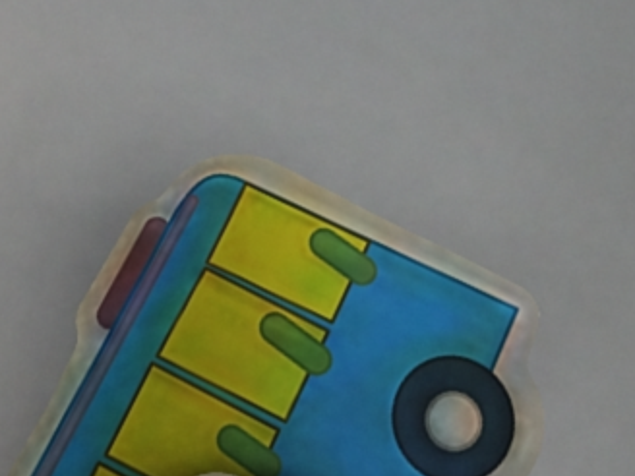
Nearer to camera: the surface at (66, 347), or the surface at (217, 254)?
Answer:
the surface at (217, 254)
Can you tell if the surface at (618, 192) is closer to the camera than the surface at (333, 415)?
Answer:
nope
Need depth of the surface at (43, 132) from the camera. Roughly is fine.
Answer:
0.18m
